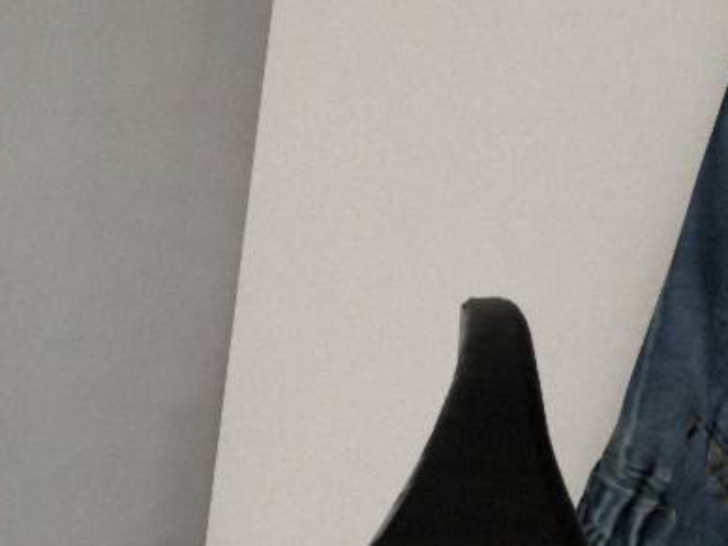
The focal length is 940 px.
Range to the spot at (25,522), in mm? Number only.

558

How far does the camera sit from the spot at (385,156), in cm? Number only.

43.9

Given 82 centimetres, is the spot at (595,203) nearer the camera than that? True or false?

true

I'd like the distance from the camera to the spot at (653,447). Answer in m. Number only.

0.277

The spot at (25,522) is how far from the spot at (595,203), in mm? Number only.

403

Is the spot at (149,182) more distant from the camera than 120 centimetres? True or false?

false

